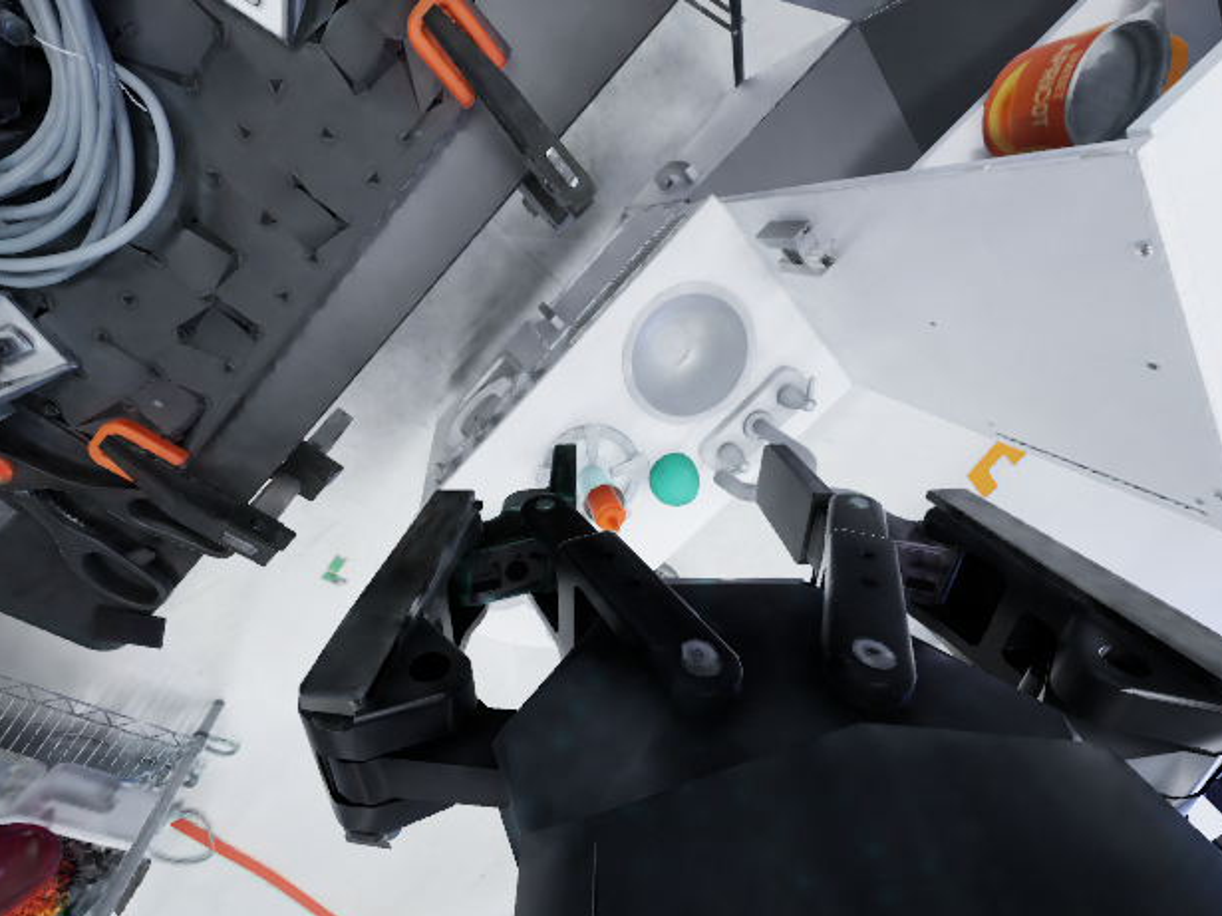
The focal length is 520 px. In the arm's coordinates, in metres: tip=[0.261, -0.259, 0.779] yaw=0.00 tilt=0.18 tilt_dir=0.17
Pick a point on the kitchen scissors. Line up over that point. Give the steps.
Kitchen scissors: pixel (20, 479)
Going straight down, the gripper lands at: (508, 278)
Offset right in the picture: about -0.311 m
Offset up in the picture: about -0.052 m
Picture right, in the arm's axes = (cos(yaw), sin(yaw)) = (cos(0.00), sin(0.00)) = (1.000, 0.000)
Picture up, in the arm's axes = (-sin(yaw), cos(yaw)) = (0.000, 1.000)
Move = offset right * picture right + offset up * picture up = -0.311 * (1.000, 0.000) + (-0.052) * (0.000, 1.000) = (-0.311, -0.052) m
New position = tip + move = (0.261, -0.259) + (-0.311, -0.052) = (-0.050, -0.311) m
Length of the move = sqrt((-0.311)^2 + (-0.052)^2) = 0.315 m
Lined up to begin with (within 0.02 m)? 0.315 >= 0.02, so no
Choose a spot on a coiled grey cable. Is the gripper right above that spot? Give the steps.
Coiled grey cable: pixel (96, 157)
Going straight down, the gripper lands at: (508, 278)
Offset right in the picture: about -0.209 m
Offset up in the picture: about 0.098 m
Picture right, in the arm's axes = (cos(yaw), sin(yaw)) = (cos(0.00), sin(0.00)) = (1.000, 0.000)
Picture up, in the arm's axes = (-sin(yaw), cos(yaw)) = (0.000, 1.000)
Move = offset right * picture right + offset up * picture up = -0.209 * (1.000, 0.000) + 0.098 * (0.000, 1.000) = (-0.209, 0.098) m
New position = tip + move = (0.261, -0.259) + (-0.209, 0.098) = (0.052, -0.161) m
Length of the move = sqrt((-0.209)^2 + 0.098^2) = 0.231 m
Lined up (within 0.02 m)? 0.231 >= 0.02, so no
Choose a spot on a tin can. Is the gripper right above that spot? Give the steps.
Tin can: pixel (1034, 118)
Going straight down, the gripper lands at: (508, 278)
Offset right in the picture: about 0.284 m
Offset up in the picture: about 0.135 m
Picture right, in the arm's axes = (cos(yaw), sin(yaw)) = (cos(0.00), sin(0.00)) = (1.000, 0.000)
Picture up, in the arm's axes = (-sin(yaw), cos(yaw)) = (0.000, 1.000)
Move = offset right * picture right + offset up * picture up = 0.284 * (1.000, 0.000) + 0.135 * (0.000, 1.000) = (0.284, 0.135) m
New position = tip + move = (0.261, -0.259) + (0.284, 0.135) = (0.545, -0.124) m
Length of the move = sqrt(0.284^2 + 0.135^2) = 0.314 m
Lined up (within 0.02 m)? 0.314 >= 0.02, so no
